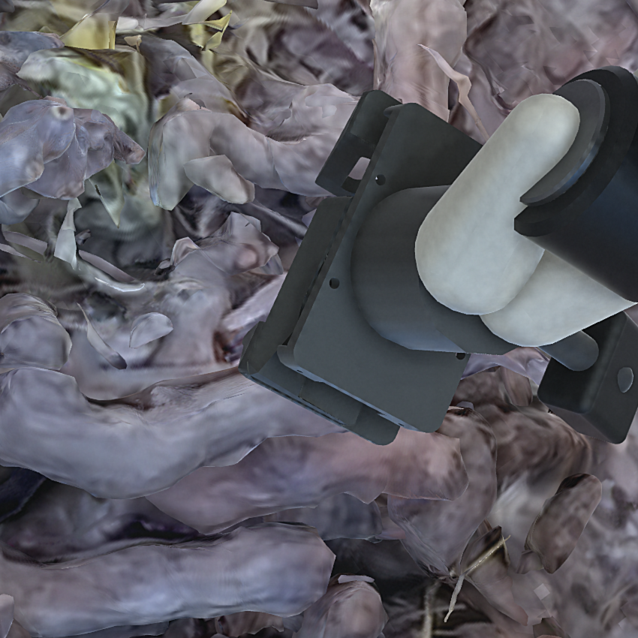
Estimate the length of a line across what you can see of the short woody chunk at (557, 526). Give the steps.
Actual size ≈ 6.4 cm
Opposite edges: (534, 570), (587, 473)
Size in pixels = sqrt((587 - 534)^2 + (570 - 473)^2) = 111 px
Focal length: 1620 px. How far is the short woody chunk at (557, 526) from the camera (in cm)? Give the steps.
Distance = focal length * actual size / size in pixels = 1620 * 6.4 / 111 = 93.4 cm
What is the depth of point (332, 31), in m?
1.001
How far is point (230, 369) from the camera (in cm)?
81.1
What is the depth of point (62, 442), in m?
0.781
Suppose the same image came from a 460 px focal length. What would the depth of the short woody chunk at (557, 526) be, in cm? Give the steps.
Distance = focal length * actual size / size in pixels = 460 * 6.4 / 111 = 26.5 cm
